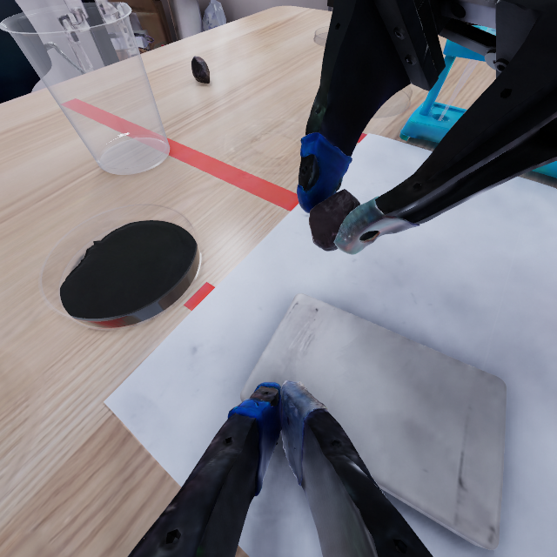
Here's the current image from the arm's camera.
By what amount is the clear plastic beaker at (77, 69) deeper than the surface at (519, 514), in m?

0.065

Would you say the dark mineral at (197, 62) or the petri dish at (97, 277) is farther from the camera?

dark mineral

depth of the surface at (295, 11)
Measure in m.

0.547

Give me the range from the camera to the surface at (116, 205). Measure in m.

0.206

